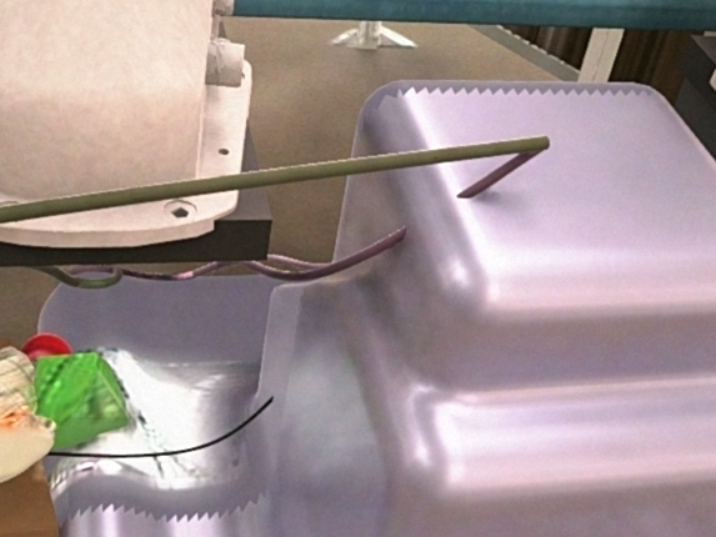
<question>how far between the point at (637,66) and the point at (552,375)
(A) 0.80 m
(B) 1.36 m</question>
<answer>(B) 1.36 m</answer>
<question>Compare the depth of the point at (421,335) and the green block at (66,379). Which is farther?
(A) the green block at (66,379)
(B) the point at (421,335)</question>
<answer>(A) the green block at (66,379)</answer>
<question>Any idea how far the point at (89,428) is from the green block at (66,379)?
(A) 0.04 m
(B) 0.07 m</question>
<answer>(A) 0.04 m</answer>
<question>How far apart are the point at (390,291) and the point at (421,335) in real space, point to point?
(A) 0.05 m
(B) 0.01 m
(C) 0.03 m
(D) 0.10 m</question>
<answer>(A) 0.05 m</answer>
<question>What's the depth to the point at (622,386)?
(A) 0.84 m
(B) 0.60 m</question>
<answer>(B) 0.60 m</answer>
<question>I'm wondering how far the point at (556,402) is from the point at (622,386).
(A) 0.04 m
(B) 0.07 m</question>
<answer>(A) 0.04 m</answer>
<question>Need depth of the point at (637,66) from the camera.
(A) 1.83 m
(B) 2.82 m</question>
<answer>(A) 1.83 m</answer>
